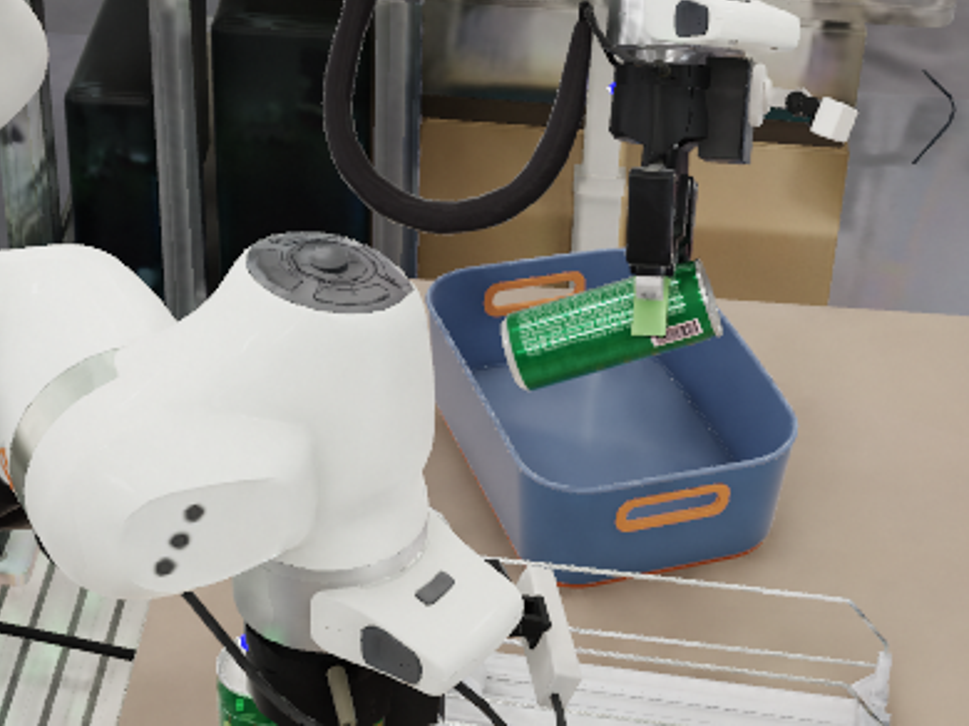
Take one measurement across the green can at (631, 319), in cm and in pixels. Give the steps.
Actual size ≈ 13.4 cm
Edges: (507, 356), (712, 296)
Size in the image = sqrt((712 - 507)^2 + (356 - 296)^2) = 214 px
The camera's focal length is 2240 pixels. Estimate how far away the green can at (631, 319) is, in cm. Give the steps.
Depth = focal length * actual size / size in the image = 2240 * 13.4 / 214 = 140.3 cm
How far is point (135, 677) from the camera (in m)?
1.416
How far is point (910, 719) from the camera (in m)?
1.416
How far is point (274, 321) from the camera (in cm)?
89.5
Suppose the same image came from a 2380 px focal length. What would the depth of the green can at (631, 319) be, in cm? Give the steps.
Depth = focal length * actual size / size in the image = 2380 * 13.4 / 214 = 149.0 cm
